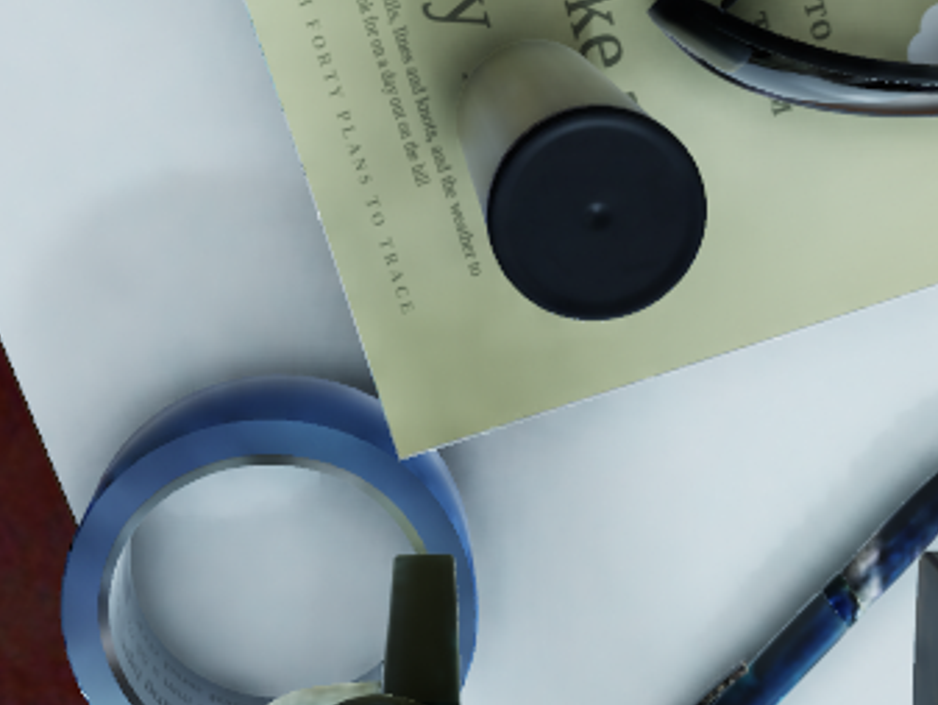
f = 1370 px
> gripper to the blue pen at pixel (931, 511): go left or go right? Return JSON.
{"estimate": "right"}
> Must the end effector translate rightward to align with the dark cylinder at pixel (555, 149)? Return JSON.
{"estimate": false}
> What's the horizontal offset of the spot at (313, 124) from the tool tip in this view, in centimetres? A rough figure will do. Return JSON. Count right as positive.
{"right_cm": -5}
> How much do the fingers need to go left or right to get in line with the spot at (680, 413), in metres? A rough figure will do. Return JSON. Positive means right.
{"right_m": 0.03}
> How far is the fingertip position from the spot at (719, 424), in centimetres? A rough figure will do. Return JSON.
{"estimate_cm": 17}
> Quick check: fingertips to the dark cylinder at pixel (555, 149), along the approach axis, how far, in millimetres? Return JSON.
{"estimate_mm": 35}
